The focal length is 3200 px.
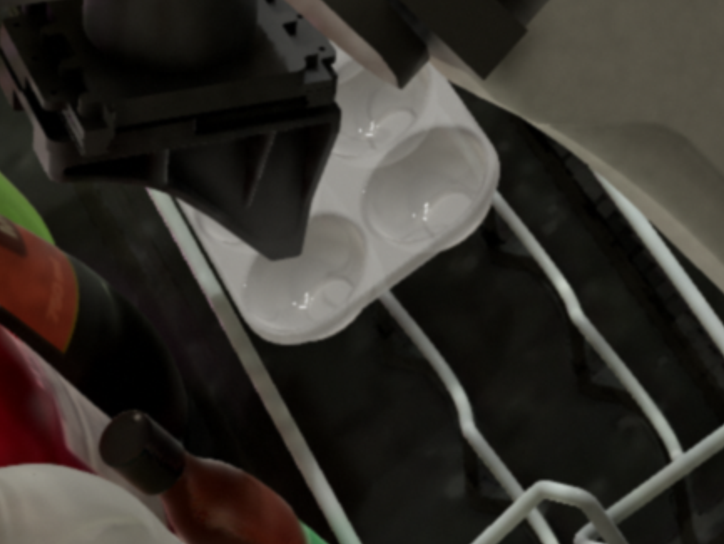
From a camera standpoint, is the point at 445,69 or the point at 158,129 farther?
the point at 158,129

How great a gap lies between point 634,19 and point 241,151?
0.37m

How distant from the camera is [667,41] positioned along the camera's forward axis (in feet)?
2.36

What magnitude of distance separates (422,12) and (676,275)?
0.37 meters

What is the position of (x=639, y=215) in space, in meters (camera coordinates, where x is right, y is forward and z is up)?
(0.093, 1.076, 0.019)

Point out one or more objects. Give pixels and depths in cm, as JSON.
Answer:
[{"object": "white wire rack", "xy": [581, 497], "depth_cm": 97.1}]

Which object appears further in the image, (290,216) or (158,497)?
(290,216)

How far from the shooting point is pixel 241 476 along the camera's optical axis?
3.280 ft

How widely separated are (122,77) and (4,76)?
6.0cm

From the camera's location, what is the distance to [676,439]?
40.95 inches

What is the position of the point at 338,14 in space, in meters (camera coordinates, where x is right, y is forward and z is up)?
(-0.005, 0.692, 0.056)

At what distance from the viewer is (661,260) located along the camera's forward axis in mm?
1060

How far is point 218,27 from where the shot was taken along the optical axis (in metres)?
1.02

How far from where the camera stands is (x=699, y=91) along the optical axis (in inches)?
28.53

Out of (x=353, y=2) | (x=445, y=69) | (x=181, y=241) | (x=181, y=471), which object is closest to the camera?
(x=353, y=2)

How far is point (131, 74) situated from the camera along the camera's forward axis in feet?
3.36

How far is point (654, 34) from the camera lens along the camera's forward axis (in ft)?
2.36

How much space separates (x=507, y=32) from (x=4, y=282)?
0.41 meters
